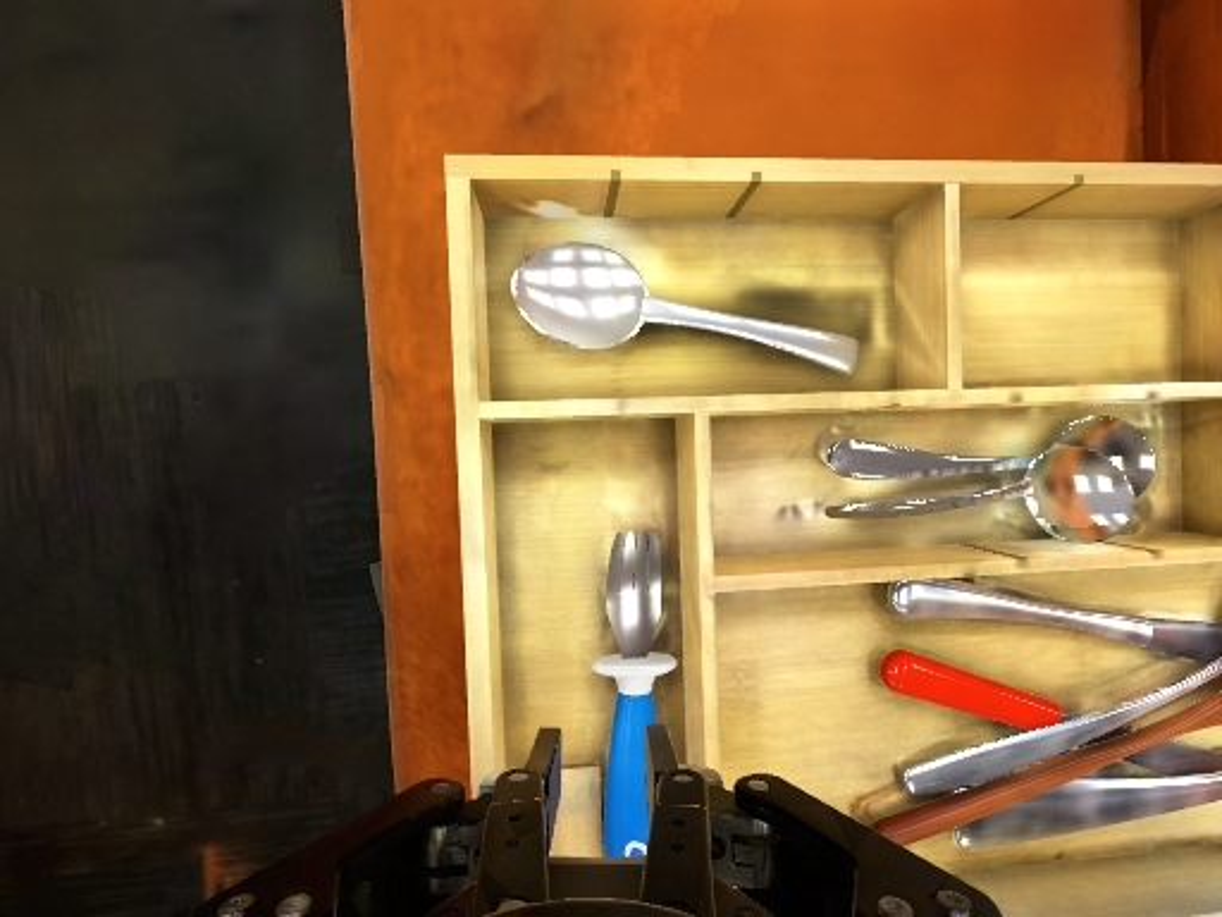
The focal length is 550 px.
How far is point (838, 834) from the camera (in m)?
0.11
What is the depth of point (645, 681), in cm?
21.5
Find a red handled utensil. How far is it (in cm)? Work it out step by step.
Location: (929, 681)
Opposite edges: (880, 664), (1058, 723)
Apparent size = √((1058 - 880)² + (723 - 664)²) = 188 px
Physical size ≈ 8.2 cm
Distance = focal length · physical size / apparent size = 550 · 8.2 / 188 = 24.0 cm
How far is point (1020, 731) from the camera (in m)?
0.24
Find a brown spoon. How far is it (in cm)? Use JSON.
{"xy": [1206, 715], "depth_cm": 23.1}
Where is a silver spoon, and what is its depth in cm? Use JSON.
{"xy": [1082, 497], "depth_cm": 23.7}
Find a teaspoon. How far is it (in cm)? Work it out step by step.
Location: (865, 459)
Opposite edges: (825, 459), (1033, 459)
Apparent size = 1033 - 825 = 208 px
Physical size ≈ 8.8 cm
Distance = focal length · physical size / apparent size = 550 · 8.8 / 208 = 23.3 cm
